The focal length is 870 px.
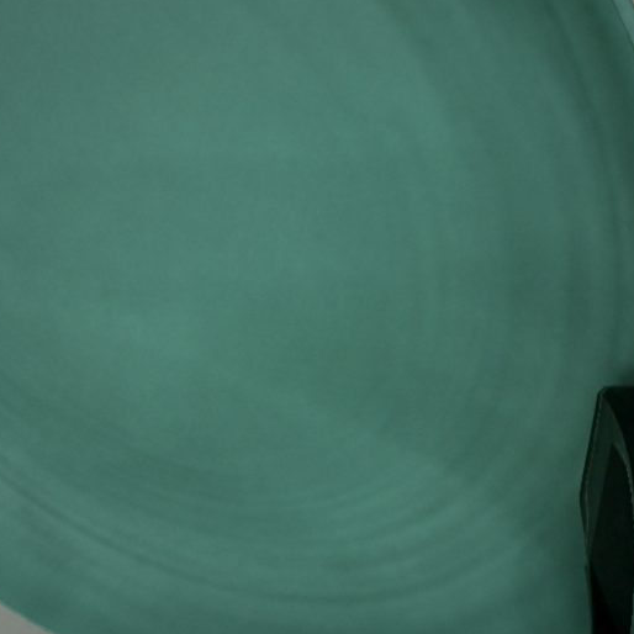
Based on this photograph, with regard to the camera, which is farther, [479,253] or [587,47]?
[479,253]

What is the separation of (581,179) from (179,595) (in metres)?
0.139

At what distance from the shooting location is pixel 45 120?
0.486ft

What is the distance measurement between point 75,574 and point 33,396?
4.5cm

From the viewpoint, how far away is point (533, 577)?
0.144m

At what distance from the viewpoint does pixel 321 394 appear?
15.7cm

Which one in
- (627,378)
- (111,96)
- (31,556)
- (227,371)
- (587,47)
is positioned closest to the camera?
(587,47)

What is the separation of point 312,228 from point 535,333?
0.038 meters

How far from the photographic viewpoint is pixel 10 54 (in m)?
0.143

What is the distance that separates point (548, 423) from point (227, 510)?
0.082 m

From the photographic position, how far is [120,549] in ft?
0.679

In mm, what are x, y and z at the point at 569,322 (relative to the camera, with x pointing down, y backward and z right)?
(1, -123, 36)

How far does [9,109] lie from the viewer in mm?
150

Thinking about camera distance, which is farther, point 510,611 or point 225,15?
point 510,611

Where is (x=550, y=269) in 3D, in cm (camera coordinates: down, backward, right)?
(-0.7, -12.1, 3.3)

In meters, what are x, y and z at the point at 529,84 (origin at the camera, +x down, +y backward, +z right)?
(-0.029, -0.107, 0.026)

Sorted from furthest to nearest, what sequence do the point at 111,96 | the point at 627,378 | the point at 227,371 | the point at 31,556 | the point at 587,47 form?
the point at 31,556
the point at 227,371
the point at 111,96
the point at 627,378
the point at 587,47

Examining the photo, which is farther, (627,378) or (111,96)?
(111,96)

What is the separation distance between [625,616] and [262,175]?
0.263 ft

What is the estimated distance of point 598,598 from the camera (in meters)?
0.107

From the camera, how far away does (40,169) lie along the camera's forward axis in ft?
0.510

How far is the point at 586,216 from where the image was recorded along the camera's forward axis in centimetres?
11.2

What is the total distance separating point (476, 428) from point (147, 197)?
0.068 meters
